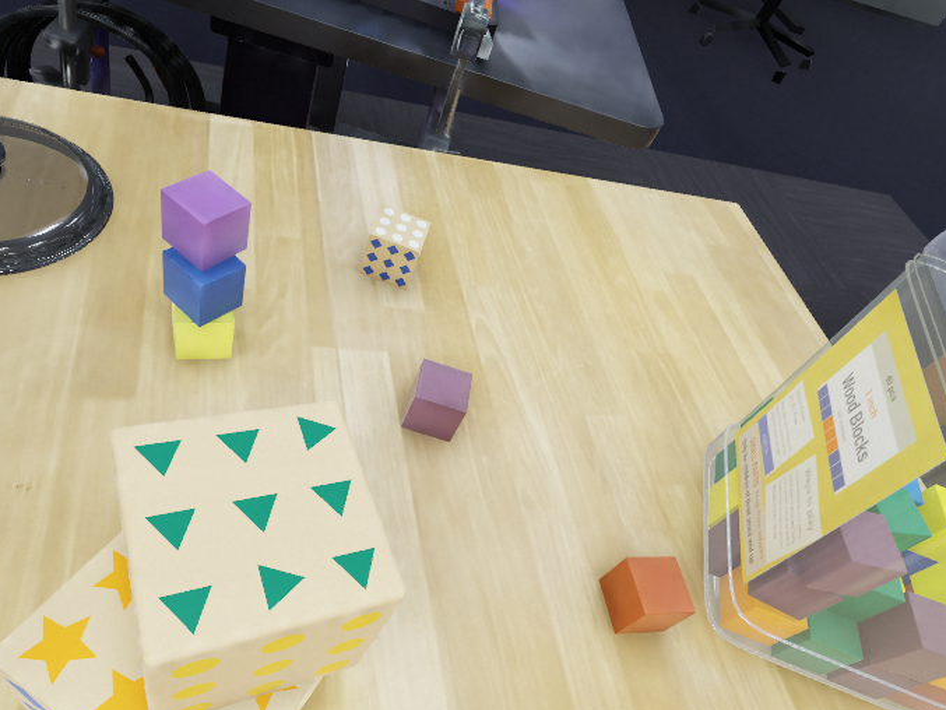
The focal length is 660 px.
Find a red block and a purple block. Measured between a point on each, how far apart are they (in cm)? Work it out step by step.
Red block: pixel (649, 608), depth ≈ 27.3 cm
Purple block: pixel (215, 235), depth ≈ 27.0 cm
Offset in the image plane ≈ 23.4 cm
Depth offset = 27.3 − 27.0 = 0.3 cm
Total distance = √(offset in the image plane² + depth offset²) = √(23.4² + 0.3²) = 23.4 cm
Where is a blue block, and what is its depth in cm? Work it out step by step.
Position in the image: (203, 301)
Edges: (163, 284), (242, 292)
Apparent span = √((242 − 163)² + (292 − 284)²) = 79 px
Physical span ≈ 3.4 cm
Distance = focal length × physical span ÷ apparent span = 660 × 3.4 ÷ 79 = 28.4 cm
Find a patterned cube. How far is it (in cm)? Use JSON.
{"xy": [81, 654], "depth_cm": 16.7}
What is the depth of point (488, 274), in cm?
41.5
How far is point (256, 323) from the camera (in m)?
0.339
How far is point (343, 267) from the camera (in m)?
0.381
